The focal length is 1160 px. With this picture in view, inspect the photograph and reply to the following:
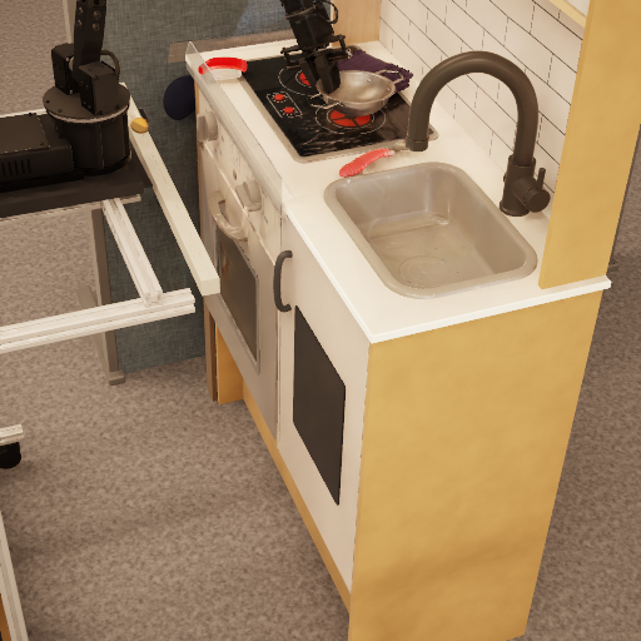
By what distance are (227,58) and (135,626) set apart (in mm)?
806

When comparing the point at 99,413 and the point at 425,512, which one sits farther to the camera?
the point at 99,413

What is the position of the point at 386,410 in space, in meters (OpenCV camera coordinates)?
(0.071, 0.097, 1.254)

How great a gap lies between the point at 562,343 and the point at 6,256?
54.34 inches

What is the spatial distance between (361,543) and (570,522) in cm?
56.2

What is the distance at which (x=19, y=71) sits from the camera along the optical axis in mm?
2945

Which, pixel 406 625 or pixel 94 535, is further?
pixel 94 535

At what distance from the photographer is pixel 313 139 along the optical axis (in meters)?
1.455

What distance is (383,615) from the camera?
149.4 centimetres

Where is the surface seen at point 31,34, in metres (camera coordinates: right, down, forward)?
(-0.775, -0.768, 3.114)

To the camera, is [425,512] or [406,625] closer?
[425,512]

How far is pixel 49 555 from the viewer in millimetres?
1744

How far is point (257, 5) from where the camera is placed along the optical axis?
67.77 inches

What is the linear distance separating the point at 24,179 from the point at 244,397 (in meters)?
0.782

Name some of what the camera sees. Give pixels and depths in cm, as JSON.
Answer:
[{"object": "oven knob", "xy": [207, 129], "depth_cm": 159.0}, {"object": "tap spout", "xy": [530, 129], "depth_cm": 127.5}, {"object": "spoon", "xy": [357, 162], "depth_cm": 139.7}, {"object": "tap lever", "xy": [542, 199], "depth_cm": 129.5}, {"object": "silver metal wok", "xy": [361, 87], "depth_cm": 150.4}]

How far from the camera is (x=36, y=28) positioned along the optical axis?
3.144 meters

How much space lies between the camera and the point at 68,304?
7.265ft

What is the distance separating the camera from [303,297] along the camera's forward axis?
4.527 ft
